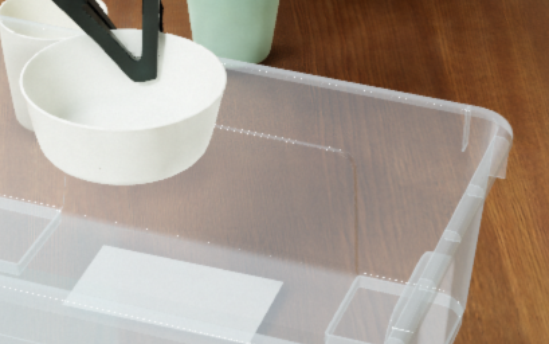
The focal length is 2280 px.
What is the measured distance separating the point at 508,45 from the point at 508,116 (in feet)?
0.344

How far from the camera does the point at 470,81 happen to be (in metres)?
1.671

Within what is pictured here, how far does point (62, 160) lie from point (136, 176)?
1.72 inches

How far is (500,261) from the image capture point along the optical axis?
1.475m

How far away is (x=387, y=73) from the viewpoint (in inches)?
66.07

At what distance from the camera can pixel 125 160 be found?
127.0 centimetres

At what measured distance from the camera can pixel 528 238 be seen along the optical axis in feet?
4.914

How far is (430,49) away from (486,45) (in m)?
0.043

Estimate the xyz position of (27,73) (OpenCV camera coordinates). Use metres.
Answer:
(-0.143, -0.057, 1.313)

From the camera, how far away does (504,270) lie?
4.808 feet

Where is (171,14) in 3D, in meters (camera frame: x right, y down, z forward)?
(-0.079, -0.121, 1.748)

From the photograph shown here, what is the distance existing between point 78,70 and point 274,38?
38.8cm

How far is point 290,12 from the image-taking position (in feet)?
5.755

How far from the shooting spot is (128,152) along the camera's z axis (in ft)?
4.155
